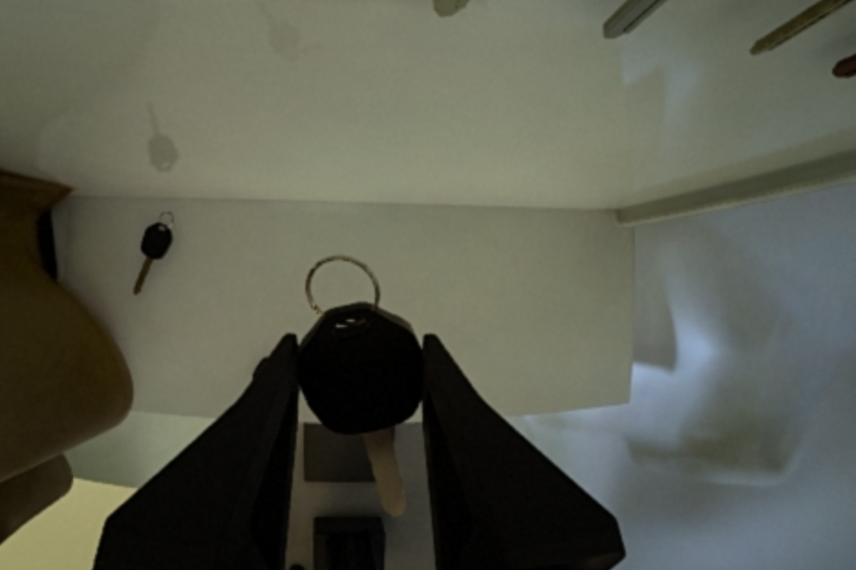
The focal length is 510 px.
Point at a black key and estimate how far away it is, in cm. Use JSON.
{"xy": [375, 369], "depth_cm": 12.9}
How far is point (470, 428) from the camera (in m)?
0.09
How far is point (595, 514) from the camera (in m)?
0.06
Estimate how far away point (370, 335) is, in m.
0.13
